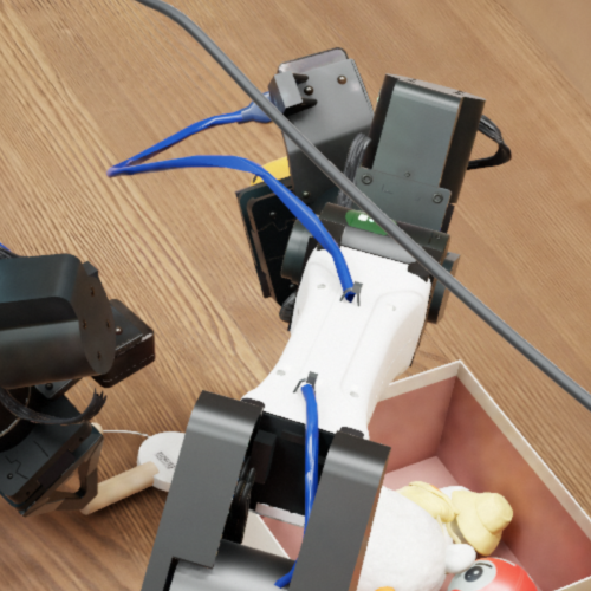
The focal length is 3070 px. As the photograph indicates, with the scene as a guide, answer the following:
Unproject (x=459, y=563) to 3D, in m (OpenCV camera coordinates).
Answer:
(0.101, 0.166, 1.894)

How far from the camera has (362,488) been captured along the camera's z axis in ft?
4.487

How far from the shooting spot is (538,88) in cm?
232.4

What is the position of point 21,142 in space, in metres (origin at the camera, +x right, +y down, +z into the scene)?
(-0.196, -0.109, 2.198)

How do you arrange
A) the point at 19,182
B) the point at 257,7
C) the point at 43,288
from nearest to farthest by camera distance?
1. the point at 43,288
2. the point at 19,182
3. the point at 257,7

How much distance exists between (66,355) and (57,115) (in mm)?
563

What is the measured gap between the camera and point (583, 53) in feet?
7.582

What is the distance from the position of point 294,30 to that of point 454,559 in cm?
57.7

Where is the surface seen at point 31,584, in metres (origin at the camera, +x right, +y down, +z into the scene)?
(-0.165, 0.180, 1.908)

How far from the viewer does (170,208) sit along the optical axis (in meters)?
2.171

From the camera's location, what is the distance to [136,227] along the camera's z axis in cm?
215.2

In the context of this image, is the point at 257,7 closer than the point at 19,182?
No

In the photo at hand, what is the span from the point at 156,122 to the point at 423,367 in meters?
0.293

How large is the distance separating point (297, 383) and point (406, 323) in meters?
0.114

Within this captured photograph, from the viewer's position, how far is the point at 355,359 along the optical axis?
4.774ft

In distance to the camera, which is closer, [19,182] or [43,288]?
[43,288]

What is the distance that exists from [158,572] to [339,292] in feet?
0.646

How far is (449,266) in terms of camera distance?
5.180 ft

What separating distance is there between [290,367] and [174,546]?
112 mm

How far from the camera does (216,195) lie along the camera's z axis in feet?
7.175

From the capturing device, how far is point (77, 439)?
1784 mm

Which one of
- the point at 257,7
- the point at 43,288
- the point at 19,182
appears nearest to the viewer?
the point at 43,288
